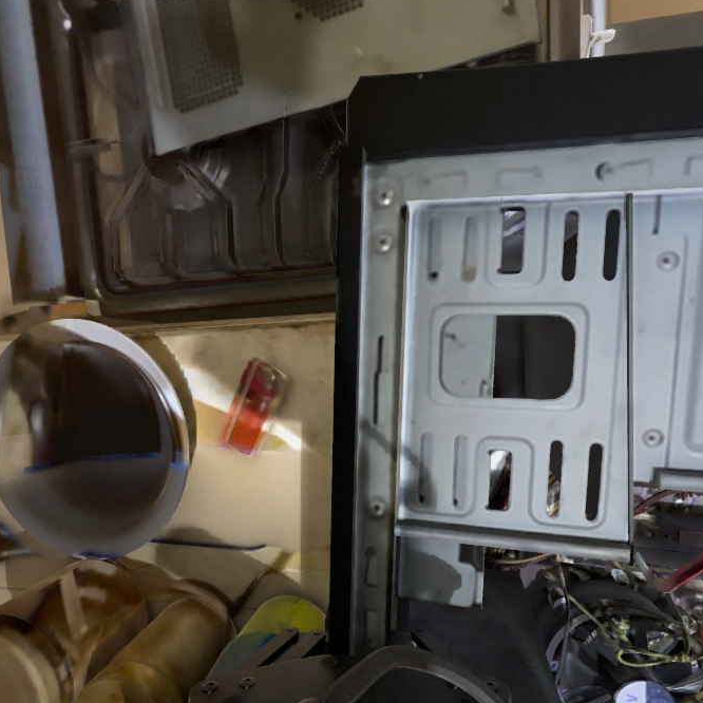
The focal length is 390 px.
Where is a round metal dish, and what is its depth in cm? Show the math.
Position in the image: (48, 422)
Edge pixels: (84, 319), (84, 559)
Size in the image = 559 - 319 = 240 px
Real size ≈ 20.6 cm
Distance = focal length × real size / size in the image = 390 × 20.6 / 240 = 33.5 cm
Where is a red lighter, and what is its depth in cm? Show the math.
Position in the image: (257, 399)
Edge pixels: (241, 452), (275, 368)
Size in the image = √((275 - 241)² + (452 - 368)²) = 91 px
Real size ≈ 7.7 cm
Distance = focal length × real size / size in the image = 390 × 7.7 / 91 = 33.0 cm
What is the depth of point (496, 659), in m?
0.194
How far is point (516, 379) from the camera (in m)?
0.285
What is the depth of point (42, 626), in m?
0.297
